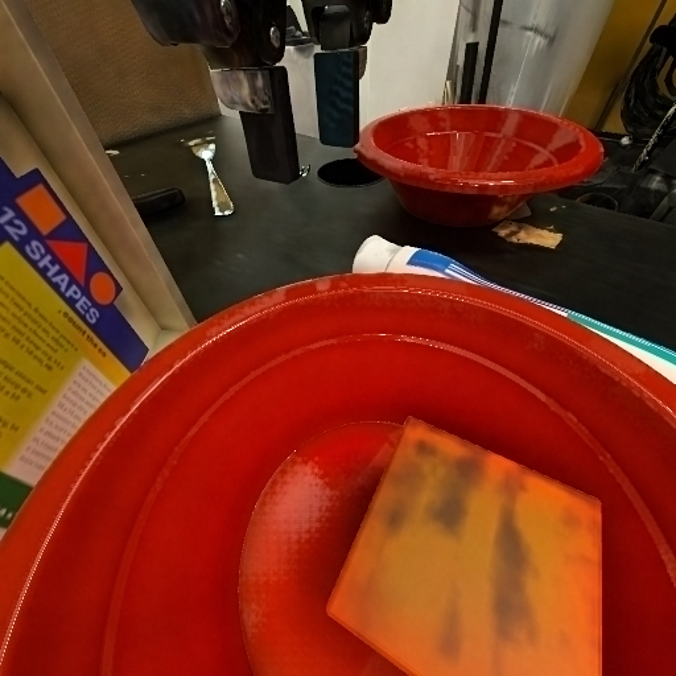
1. Give the 3D distance separating pixel x=157, y=405 and the silver utensil near x=219, y=201.
0.238 m
2. Give the 3D distance separating the red bowl near x=473, y=176 and pixel x=152, y=103.
0.465 m
3. Give the 3D distance separating pixel x=87, y=651 and pixel x=7, y=285.
0.097 m
4. Give the 3D distance separating pixel x=497, y=272 and pixel x=87, y=276.
0.219 m
5. What's the camera depth reading for the red bowl near x=473, y=176?
0.181 m
6. Am I right that pixel x=499, y=417 is closer to the camera than the silver utensil near x=219, y=201, or not? Write 1 for yes and 0 for no.
1
7. Depth of pixel x=157, y=405 from the viewer?
0.091 m
